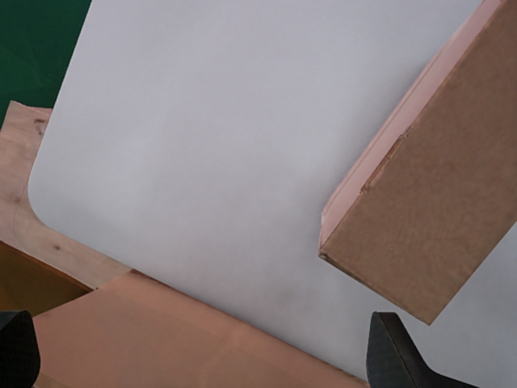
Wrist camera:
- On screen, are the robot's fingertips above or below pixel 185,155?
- below
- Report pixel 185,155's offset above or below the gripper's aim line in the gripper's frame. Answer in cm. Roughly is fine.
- 2 centimetres down
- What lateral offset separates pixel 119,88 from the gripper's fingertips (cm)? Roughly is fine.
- 13 centimetres to the left
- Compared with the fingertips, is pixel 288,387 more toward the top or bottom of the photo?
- bottom
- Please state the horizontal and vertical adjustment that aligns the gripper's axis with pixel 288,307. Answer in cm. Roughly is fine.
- 5 centimetres to the right / 17 centimetres down
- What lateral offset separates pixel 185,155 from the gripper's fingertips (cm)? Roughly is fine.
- 6 centimetres to the left
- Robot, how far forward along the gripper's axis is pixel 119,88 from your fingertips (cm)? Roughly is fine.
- 33 centimetres
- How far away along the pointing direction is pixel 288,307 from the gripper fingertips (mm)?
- 243 millimetres
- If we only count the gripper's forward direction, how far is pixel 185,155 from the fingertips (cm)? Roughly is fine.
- 30 centimetres
